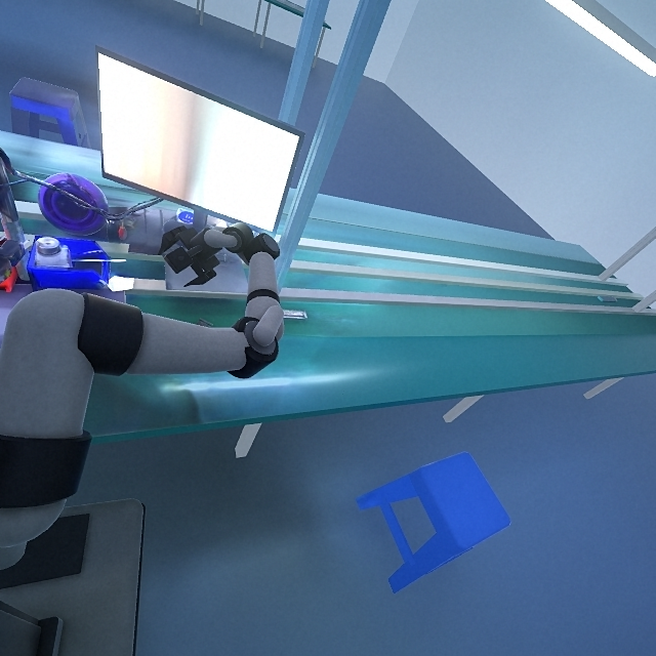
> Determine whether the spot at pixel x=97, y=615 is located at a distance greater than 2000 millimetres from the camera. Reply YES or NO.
NO
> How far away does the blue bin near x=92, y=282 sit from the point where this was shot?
869 millimetres
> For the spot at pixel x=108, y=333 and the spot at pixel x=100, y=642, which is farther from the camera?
the spot at pixel x=100, y=642
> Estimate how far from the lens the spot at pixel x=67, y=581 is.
928 millimetres
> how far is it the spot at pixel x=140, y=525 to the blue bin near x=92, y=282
749 millimetres
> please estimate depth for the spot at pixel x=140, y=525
1085 millimetres
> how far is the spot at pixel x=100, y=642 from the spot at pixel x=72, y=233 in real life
1054 millimetres
